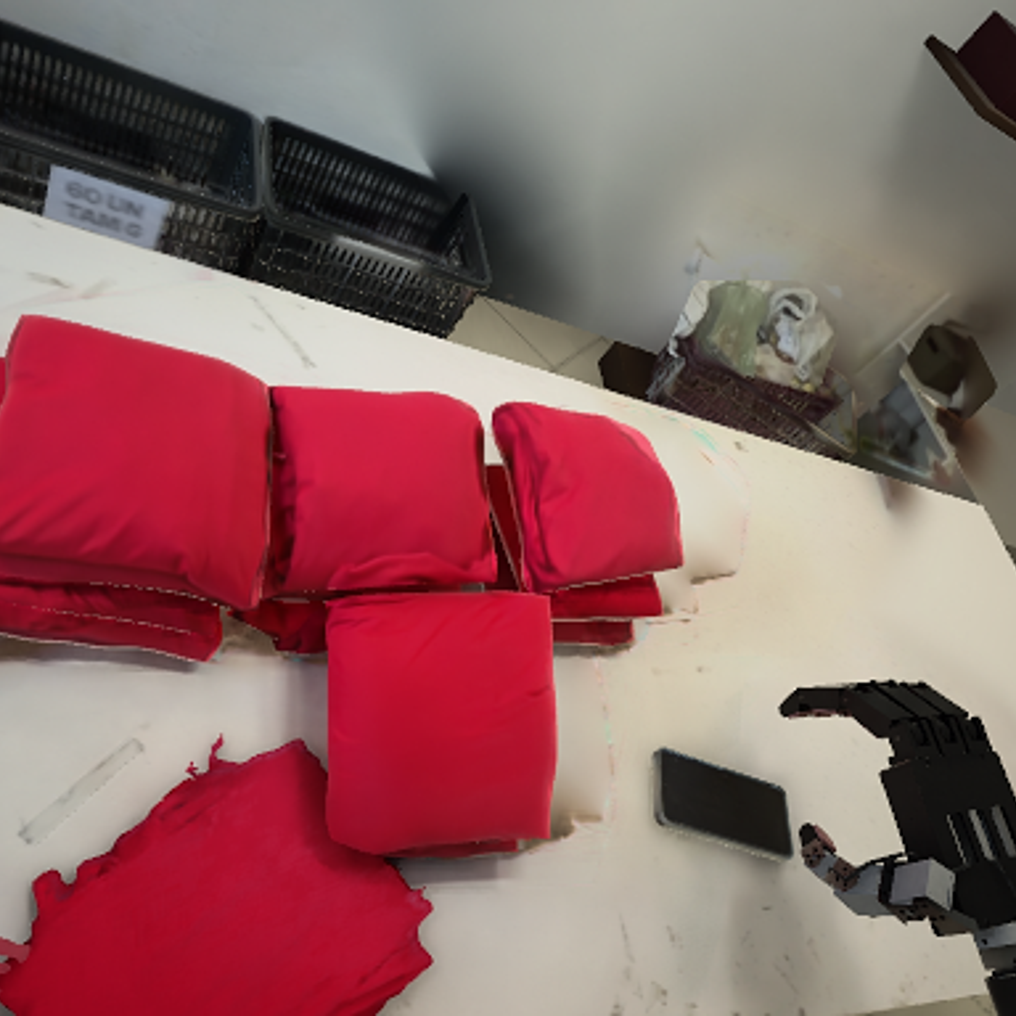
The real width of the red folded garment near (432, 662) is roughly eighteen centimetres.
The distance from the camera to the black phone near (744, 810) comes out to ninety-three centimetres.
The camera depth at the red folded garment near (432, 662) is seventy centimetres.
